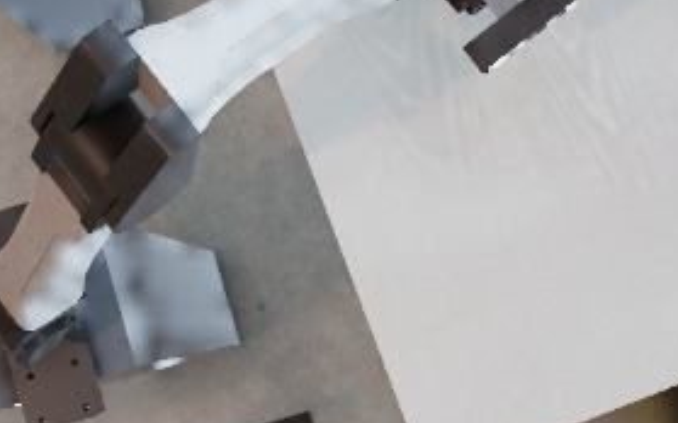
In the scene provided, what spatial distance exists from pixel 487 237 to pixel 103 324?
0.351 metres

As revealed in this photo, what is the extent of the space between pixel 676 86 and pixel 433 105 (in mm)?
222

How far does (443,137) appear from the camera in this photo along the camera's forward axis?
1.139 meters

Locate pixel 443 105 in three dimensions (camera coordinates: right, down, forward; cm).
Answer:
(9.5, -9.6, 114.1)

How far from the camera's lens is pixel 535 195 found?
113.1cm

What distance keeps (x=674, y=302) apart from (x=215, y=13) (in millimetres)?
552

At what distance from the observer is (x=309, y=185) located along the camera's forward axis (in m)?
1.883

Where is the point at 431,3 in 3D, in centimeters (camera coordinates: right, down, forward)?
(8.5, -19.1, 114.9)

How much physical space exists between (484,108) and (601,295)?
0.197 meters

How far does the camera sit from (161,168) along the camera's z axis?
0.745 m

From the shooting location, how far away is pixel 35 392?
1.133 metres

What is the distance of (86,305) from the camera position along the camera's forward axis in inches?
45.08

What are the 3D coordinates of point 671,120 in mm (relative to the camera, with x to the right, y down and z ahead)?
(302, -82, 1130)

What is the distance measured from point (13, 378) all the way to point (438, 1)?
0.507 m

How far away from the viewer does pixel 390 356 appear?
1127 mm

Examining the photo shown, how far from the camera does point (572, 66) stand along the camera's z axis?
1138mm

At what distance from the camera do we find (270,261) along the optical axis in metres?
1.878
